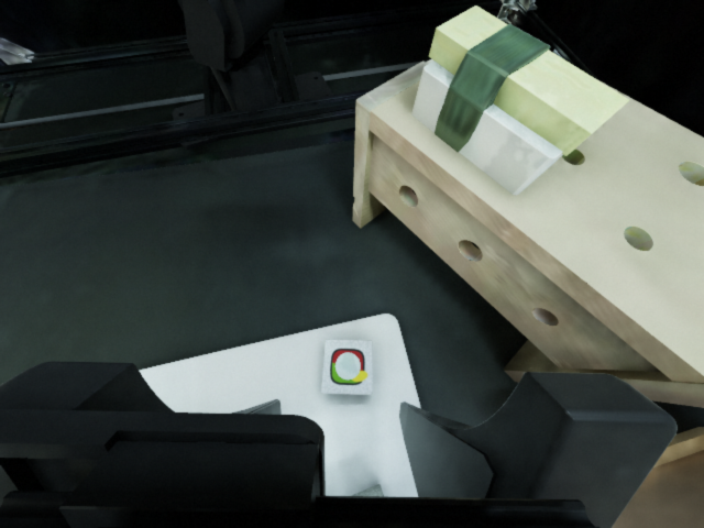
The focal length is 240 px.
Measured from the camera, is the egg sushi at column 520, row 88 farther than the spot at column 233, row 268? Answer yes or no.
No.
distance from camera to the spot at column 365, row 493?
The spot at column 365, row 493 is at a depth of 163 mm.
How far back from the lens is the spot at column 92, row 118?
The spot at column 92, row 118 has a depth from the camera of 306 mm.
